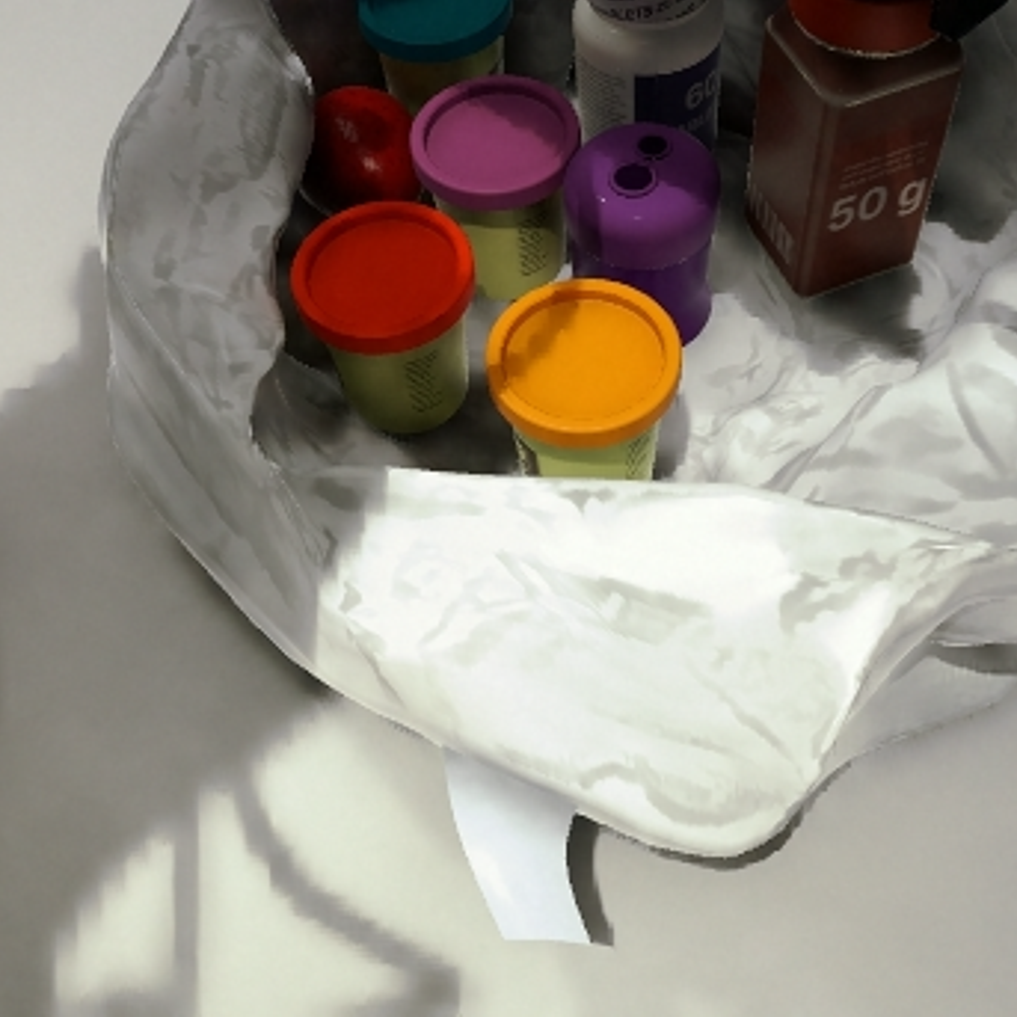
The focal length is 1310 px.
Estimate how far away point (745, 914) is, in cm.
31.3
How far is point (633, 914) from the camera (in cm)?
31.5
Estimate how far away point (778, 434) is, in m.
0.38
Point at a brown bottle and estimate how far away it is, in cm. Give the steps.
Location: (846, 146)
Opposite edges: (753, 142), (933, 180)
Size in pixels = sqrt((933 - 753)**2 + (180 - 142)**2) = 184 px
Physical size ~ 5.4 cm
Depth = focal length * physical size / size in pixels = 1310 * 5.4 / 184 = 38.4 cm
